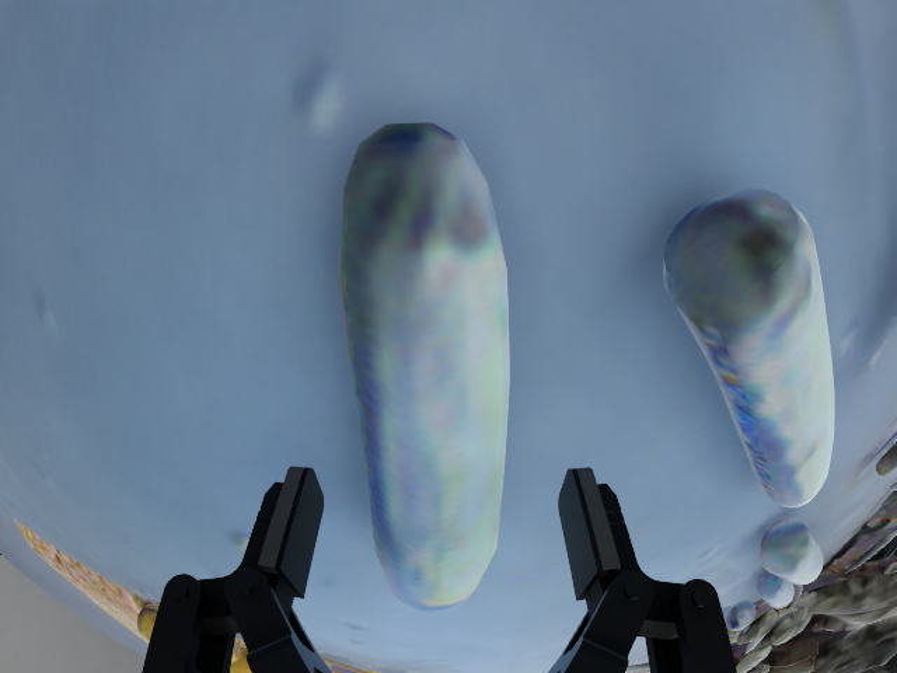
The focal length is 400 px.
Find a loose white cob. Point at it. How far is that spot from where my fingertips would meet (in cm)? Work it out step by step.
Where the fingertips would meet: pixel (440, 478), depth ~ 12.5 cm
Loose white cob: pixel (425, 331), depth ~ 8.1 cm
Ahead = object depth - fingertip depth = 8.1 - 12.5 = -4.4 cm
Right of the fingertips ~ -0.2 cm
Down from the fingertips ~ -4.7 cm
Total distance = sqrt(ahead**2 + right**2 + down**2) = sqrt((-4.4)**2 + (-0.2)**2 + (-4.7)**2) = 6.4 cm
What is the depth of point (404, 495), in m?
0.108
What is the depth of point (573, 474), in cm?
11.2
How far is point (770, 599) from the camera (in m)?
0.258
